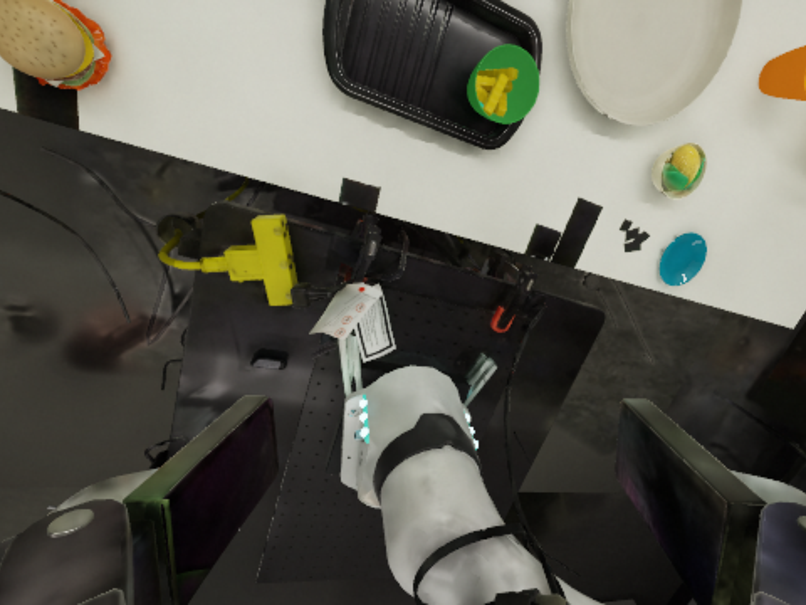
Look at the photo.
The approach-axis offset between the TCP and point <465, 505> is 20.7 cm.
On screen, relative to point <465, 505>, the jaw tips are higher.
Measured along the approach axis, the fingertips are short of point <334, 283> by 41.0 cm.
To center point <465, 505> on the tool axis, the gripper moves 1.4 cm to the right and 19.3 cm down.
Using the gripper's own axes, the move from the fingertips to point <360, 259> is 11.4 cm to the left, 1.3 cm up and 38.7 cm forward.
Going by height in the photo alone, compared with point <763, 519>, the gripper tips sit higher.
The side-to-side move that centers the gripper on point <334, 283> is 15.5 cm to the left.
